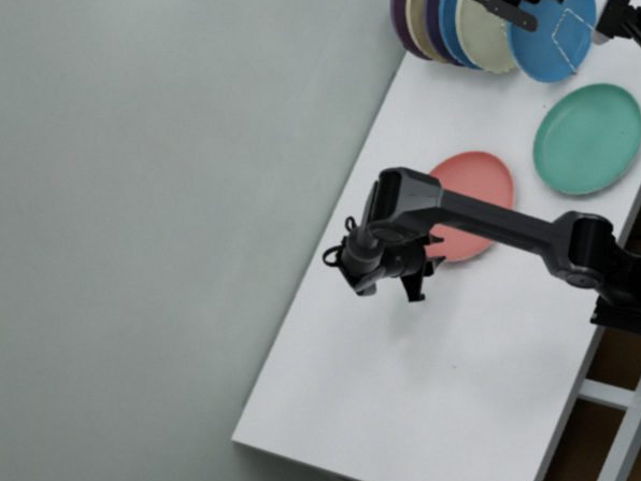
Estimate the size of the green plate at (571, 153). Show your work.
Real span: about 19.8 cm
Edge pixels: (544, 182), (632, 95)
Apparent span = sqrt((632 - 544)^2 + (182 - 95)^2) = 124 px
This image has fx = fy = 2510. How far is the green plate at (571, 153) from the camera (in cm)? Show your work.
Distance = focal length * real span / apparent span = 2510 * 19.8 / 124 = 400.8 cm
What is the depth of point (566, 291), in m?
3.92
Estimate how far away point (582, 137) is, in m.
4.05
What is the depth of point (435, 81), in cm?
426.7
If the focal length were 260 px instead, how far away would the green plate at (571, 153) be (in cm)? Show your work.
Distance = focal length * real span / apparent span = 260 * 19.8 / 124 = 41.5 cm
